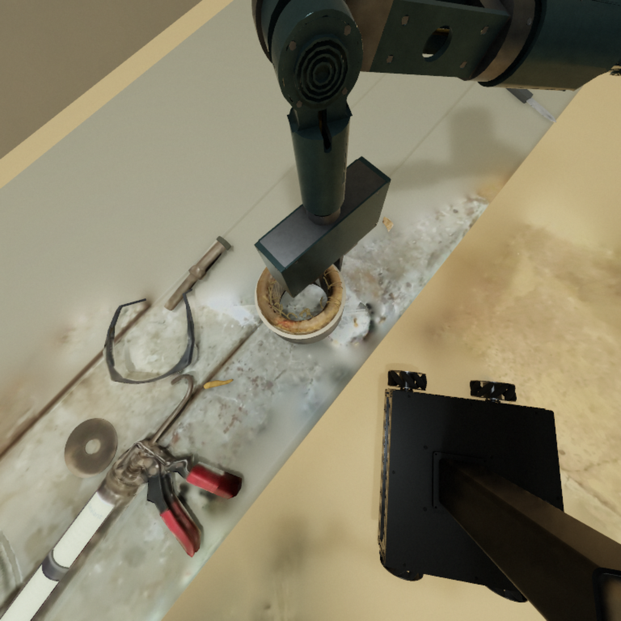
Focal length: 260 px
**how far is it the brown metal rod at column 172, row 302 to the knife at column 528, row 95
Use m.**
around 0.855 meters

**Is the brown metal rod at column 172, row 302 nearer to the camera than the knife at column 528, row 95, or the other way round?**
the brown metal rod

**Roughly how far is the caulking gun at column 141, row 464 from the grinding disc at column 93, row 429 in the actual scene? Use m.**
around 0.130 meters

